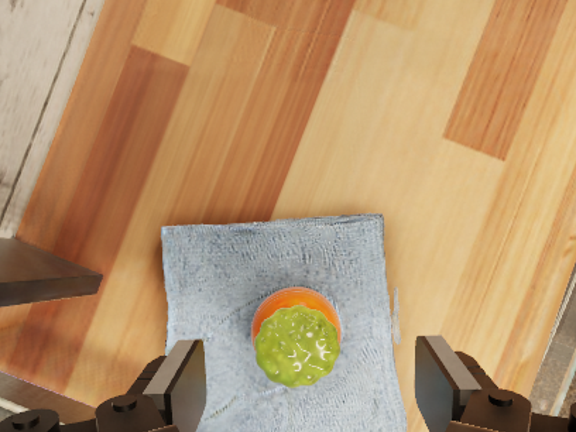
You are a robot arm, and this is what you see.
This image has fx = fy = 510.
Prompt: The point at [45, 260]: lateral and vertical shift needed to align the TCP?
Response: 11 centimeters to the left; 2 centimeters up

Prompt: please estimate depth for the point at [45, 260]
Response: 21 centimeters

